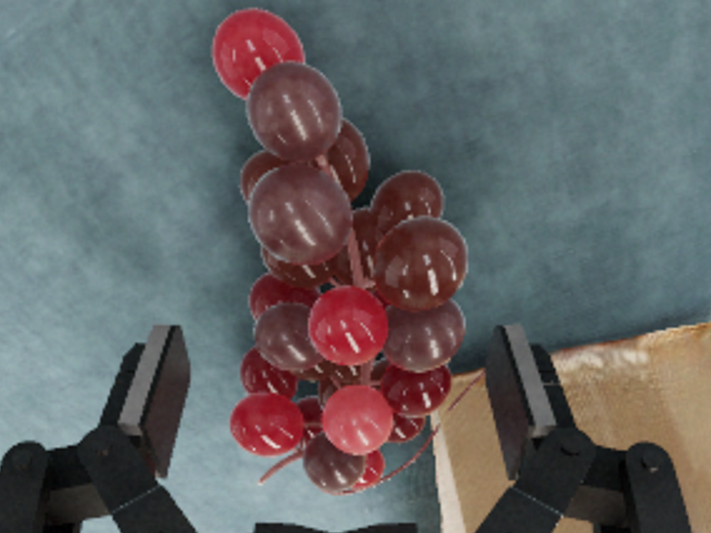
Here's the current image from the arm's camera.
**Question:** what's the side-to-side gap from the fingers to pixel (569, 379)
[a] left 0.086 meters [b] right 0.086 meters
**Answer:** b

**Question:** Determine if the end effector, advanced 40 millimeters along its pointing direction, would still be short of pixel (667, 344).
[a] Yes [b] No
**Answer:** b

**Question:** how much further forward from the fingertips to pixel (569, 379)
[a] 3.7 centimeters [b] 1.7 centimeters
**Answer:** b

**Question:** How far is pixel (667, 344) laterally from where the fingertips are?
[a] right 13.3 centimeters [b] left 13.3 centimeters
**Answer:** a

